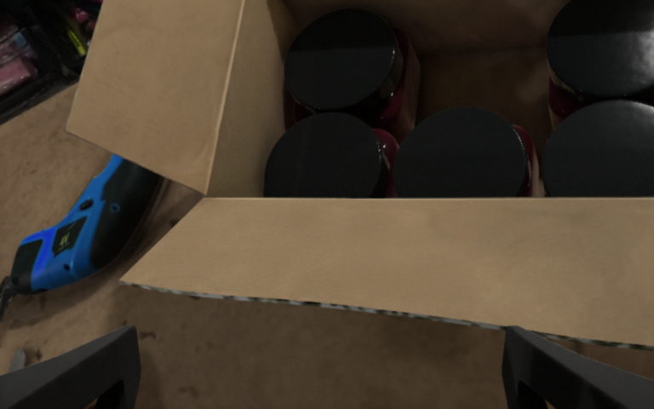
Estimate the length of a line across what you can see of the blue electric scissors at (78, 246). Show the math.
Real size ~ 5.2 cm
Edges: (57, 223), (101, 270)
Size in the image = sqrt((101 - 57)**2 + (270 - 223)**2) = 64 px
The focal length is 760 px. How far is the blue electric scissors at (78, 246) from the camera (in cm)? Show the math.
Depth = focal length * real size / size in the image = 760 * 5.2 / 64 = 61.8 cm
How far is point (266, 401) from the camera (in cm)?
53.8
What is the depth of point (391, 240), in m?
0.38
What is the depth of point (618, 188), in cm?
43.5
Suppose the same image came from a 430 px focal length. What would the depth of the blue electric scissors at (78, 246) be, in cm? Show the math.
Depth = focal length * real size / size in the image = 430 * 5.2 / 64 = 34.9 cm
